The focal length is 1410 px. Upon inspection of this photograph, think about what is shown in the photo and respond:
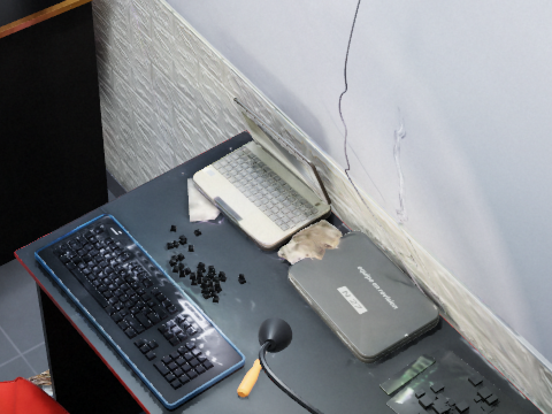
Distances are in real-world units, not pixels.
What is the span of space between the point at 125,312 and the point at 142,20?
93.6 centimetres

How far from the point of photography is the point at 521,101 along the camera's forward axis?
2.399 meters

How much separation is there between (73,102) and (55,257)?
2.894 ft

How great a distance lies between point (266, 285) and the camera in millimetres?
2925

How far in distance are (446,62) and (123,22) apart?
127.8cm

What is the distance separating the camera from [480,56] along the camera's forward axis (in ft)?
8.005

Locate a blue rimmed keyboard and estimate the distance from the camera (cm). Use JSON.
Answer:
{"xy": [109, 282], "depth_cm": 288.5}

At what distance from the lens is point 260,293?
2911 mm

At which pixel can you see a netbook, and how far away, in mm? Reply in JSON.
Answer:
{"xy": [244, 190], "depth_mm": 3070}

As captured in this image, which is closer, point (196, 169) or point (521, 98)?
point (521, 98)

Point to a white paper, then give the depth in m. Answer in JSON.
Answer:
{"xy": [197, 213], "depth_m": 3.050}

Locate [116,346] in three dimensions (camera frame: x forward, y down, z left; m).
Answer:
(2.781, 0.275, 0.313)

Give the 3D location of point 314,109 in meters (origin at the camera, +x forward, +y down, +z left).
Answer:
(2.998, -0.207, -0.082)

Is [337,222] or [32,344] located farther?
[32,344]

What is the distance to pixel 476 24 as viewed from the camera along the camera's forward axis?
240.8 centimetres

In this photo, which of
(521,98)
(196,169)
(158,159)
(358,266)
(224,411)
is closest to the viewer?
(521,98)

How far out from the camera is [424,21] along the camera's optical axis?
2.528 m

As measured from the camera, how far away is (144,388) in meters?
2.746

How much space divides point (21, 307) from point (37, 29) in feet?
2.704

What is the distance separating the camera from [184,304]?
9.386ft
